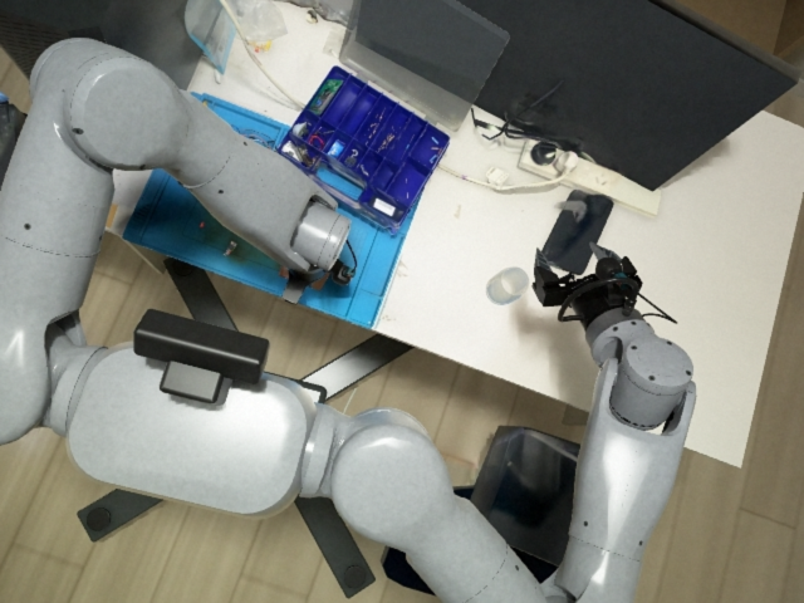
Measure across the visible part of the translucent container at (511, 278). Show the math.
Real size ≈ 5.8 cm
Edge pixels: (498, 271), (516, 300)
Apparent size = √((516 − 498)² + (300 − 271)²) = 34 px
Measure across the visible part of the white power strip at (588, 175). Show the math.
Real size ≈ 28.3 cm
Edge pixels: (523, 150), (659, 204)
Apparent size = √((659 − 523)² + (204 − 150)²) = 146 px
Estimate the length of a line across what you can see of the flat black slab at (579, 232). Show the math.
Real size ≈ 9.0 cm
Edge pixels: (555, 222), (597, 240)
Apparent size = √((597 − 555)² + (240 − 222)²) = 46 px
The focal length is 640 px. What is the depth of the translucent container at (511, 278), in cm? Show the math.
Depth = focal length × real size ÷ apparent size = 640 × 5.8 ÷ 34 = 109.2 cm
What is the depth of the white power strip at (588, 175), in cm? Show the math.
Depth = focal length × real size ÷ apparent size = 640 × 28.3 ÷ 146 = 124.1 cm
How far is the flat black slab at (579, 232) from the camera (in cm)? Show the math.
Depth = focal length × real size ÷ apparent size = 640 × 9.0 ÷ 46 = 125.2 cm
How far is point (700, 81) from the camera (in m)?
0.953
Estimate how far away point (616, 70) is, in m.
1.005
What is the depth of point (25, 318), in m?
0.581
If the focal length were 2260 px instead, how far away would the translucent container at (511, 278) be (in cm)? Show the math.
Depth = focal length × real size ÷ apparent size = 2260 × 5.8 ÷ 34 = 385.5 cm
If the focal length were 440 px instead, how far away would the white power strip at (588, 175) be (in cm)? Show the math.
Depth = focal length × real size ÷ apparent size = 440 × 28.3 ÷ 146 = 85.3 cm
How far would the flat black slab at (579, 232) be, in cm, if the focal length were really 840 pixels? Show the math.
Depth = focal length × real size ÷ apparent size = 840 × 9.0 ÷ 46 = 164.3 cm
